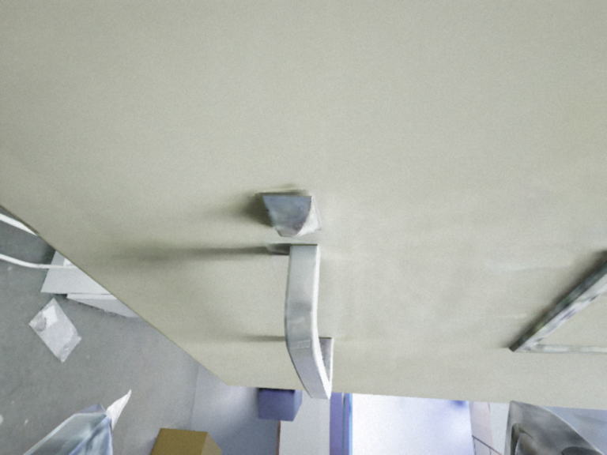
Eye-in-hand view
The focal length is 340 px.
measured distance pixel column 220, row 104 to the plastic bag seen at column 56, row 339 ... 1.637 m
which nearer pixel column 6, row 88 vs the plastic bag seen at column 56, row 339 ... pixel column 6, row 88
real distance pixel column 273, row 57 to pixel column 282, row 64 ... 0.002 m
